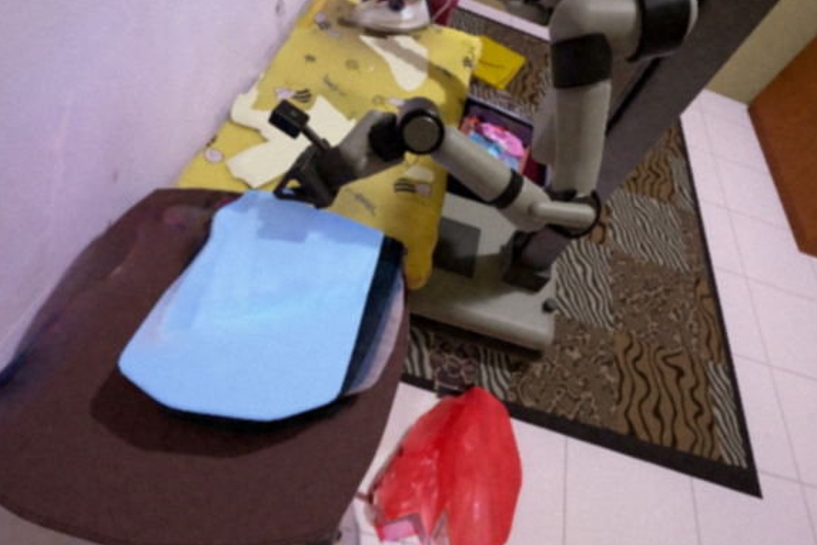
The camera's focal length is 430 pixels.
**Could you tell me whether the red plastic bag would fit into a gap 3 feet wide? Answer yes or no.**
Yes.

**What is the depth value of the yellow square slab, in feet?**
The yellow square slab sits 7.3 feet from the camera.

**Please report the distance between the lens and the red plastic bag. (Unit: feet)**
Along the camera's viewing axis, the red plastic bag is 3.7 feet out.

